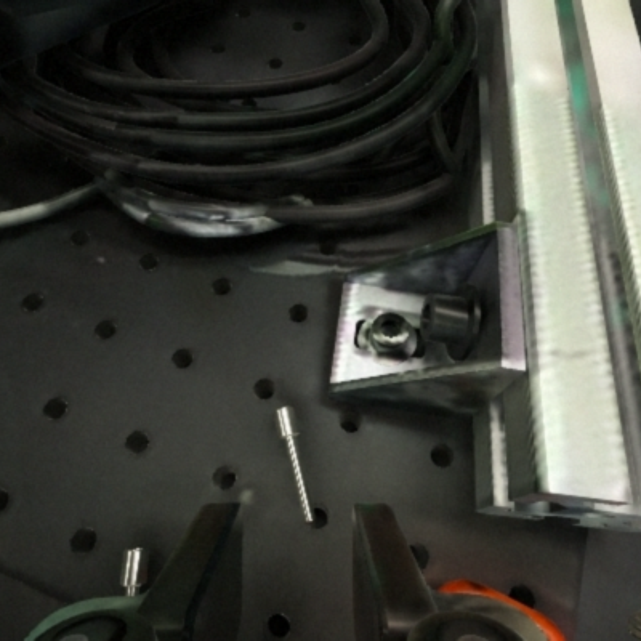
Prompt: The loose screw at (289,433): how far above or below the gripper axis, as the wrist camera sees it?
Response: Up: 1.4 cm

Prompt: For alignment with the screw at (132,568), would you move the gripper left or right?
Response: Left

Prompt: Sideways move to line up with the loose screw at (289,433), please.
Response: Left: 0.4 cm

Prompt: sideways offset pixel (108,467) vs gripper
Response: Left: 5.0 cm

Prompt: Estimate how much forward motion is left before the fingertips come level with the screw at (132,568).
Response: Roughly 2.1 cm

